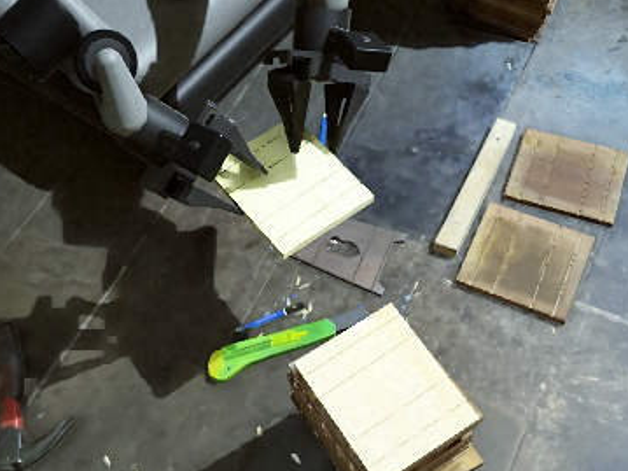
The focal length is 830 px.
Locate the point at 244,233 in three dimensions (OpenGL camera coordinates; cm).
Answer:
(-9.2, 0.2, -107.8)

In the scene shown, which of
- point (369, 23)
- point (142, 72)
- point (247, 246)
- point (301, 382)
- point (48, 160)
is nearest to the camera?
point (301, 382)

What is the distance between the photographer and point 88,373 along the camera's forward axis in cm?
97.9

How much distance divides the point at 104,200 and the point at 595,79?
0.71 metres

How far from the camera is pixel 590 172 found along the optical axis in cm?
109.9

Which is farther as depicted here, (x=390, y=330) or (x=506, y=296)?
(x=506, y=296)

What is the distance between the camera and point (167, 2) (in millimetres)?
1030

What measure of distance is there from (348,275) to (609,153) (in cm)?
39.0

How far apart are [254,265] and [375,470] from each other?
0.39 m

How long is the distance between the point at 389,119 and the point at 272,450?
498mm

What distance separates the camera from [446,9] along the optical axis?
1.27 meters

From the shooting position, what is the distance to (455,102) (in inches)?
46.66

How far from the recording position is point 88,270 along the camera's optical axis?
1056 mm

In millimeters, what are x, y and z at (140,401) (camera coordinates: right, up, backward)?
(-202, -194, -958)

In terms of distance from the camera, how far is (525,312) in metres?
1.00

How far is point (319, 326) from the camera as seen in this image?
0.99 metres

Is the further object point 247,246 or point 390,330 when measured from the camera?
point 247,246
